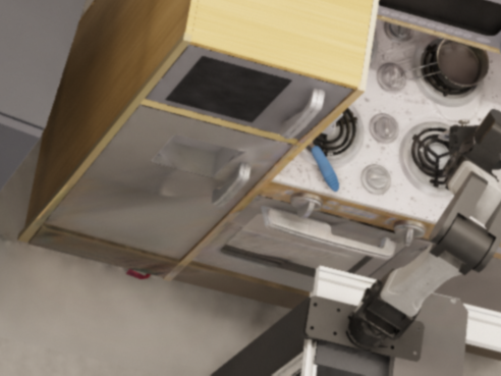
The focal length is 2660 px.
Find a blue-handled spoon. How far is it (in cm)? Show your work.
Pixel: (326, 169)
Opposite edges: (314, 145), (336, 190)
Span in the image = √((336 - 314)² + (190 - 145)²) = 50 px
Actual span ≈ 8.4 cm
Distance = focal length · actual span / span in the image = 2660 · 8.4 / 50 = 446.9 cm
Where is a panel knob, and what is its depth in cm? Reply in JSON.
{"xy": [301, 206], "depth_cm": 452.2}
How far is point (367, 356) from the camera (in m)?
4.323
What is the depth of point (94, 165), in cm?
451.5
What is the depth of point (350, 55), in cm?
406.3
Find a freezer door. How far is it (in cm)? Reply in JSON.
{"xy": [196, 71], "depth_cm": 408.3}
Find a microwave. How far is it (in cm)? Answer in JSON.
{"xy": [467, 11], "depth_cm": 429.5}
